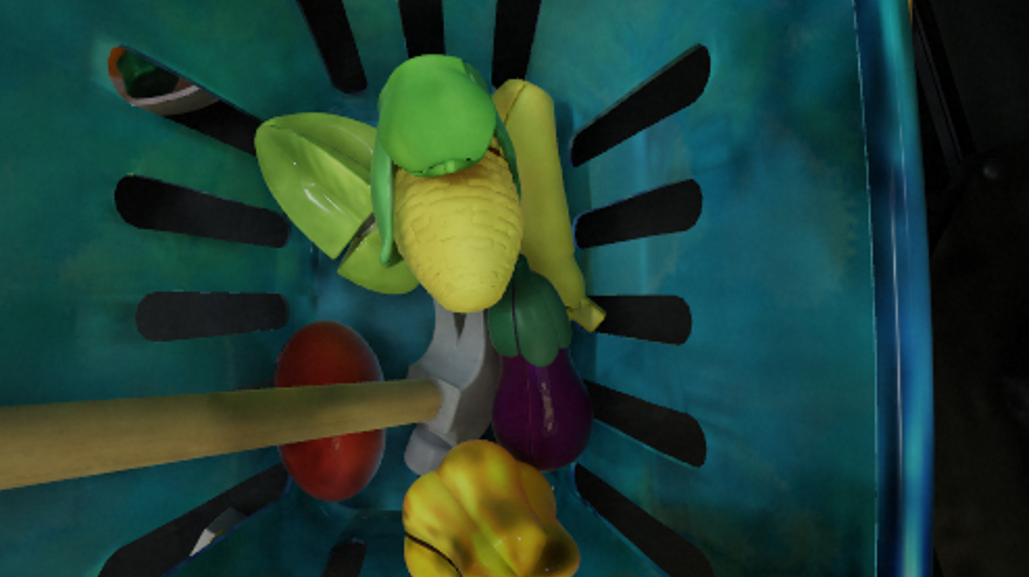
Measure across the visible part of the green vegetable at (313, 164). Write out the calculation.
Actual span ≈ 4.5 cm
Opposite edges: (310, 239), (316, 112)
Apparent span = √((316 - 310)² + (239 - 112)²) = 127 px
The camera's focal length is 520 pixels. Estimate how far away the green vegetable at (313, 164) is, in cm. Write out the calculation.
Distance = focal length × actual span / apparent span = 520 × 4.5 / 127 = 18.4 cm
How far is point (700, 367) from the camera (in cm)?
13.5
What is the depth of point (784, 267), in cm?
10.9
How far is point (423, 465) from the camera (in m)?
0.187
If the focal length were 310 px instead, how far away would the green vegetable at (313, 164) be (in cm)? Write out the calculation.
Distance = focal length × actual span / apparent span = 310 × 4.5 / 127 = 11.0 cm
